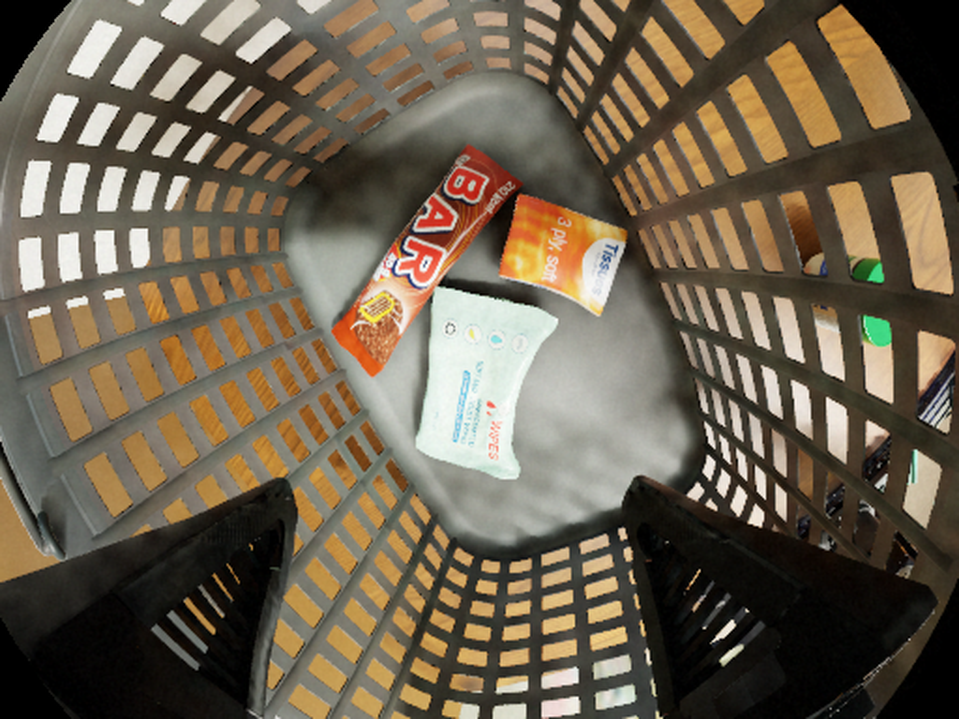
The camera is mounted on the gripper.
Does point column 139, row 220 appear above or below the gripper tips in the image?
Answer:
Above
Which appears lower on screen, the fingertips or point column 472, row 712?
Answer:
Point column 472, row 712
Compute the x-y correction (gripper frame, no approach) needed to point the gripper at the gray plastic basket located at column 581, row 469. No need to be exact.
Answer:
Right 9 cm, down 12 cm
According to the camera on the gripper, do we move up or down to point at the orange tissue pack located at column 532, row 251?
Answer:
Up
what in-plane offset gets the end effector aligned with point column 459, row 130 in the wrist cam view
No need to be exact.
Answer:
Left 0 cm, up 13 cm
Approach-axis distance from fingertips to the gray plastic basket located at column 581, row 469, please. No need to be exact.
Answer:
16 cm
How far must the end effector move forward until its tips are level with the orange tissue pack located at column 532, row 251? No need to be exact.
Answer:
15 cm
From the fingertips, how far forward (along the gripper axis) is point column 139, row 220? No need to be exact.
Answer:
9 cm
